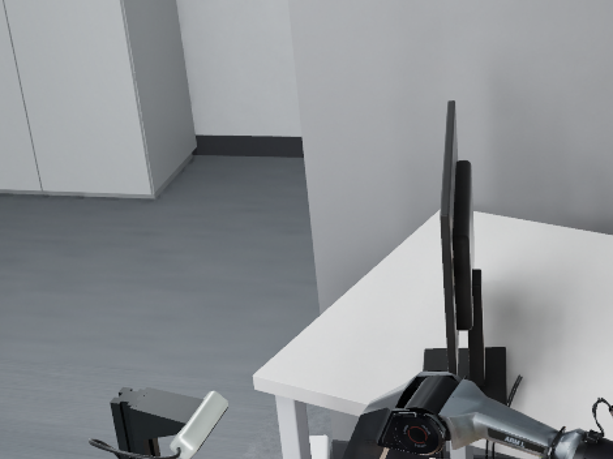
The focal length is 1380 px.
Q1. Range to the screen near (x=458, y=183)? [m]
A1. ~2.36 metres

Q2. is the point at (x=424, y=110) closer than 2 metres to the camera
(Y/N)
A2. N

Q3. I need the actual distance from the screen near (x=458, y=183) to the point at (x=578, y=359), not the on-screen one. [m]
A3. ~0.36 metres

Q4. Give the depth of the point at (x=544, y=412) relative to the camera. [m]
A4. ~2.25 metres

Q5. What's the range from the camera to the point at (x=496, y=370)? [m]
A5. ~2.36 metres

Q6. how far away is the point at (x=575, y=265) from the camera in this shot
[m]
A6. ~2.69 metres

